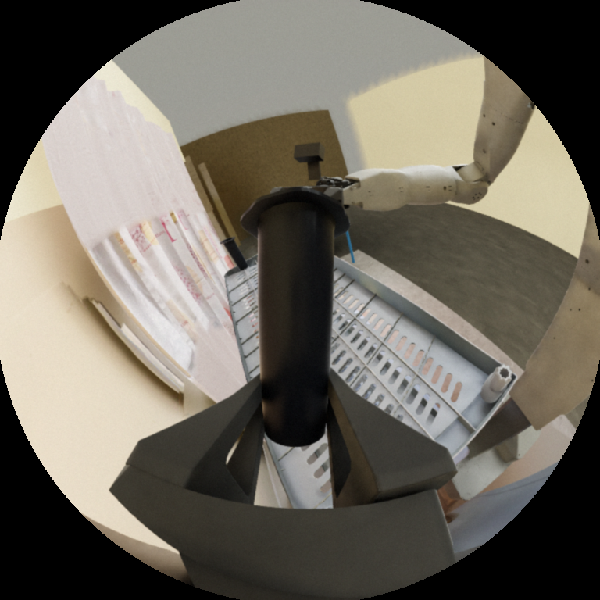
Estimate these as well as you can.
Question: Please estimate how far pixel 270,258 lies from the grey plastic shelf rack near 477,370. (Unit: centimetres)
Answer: 27.6 cm or so.

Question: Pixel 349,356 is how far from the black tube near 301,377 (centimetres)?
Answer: I'd say 21.5 cm.

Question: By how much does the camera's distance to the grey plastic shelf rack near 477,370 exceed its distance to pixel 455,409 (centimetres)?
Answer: 2.6 cm farther.

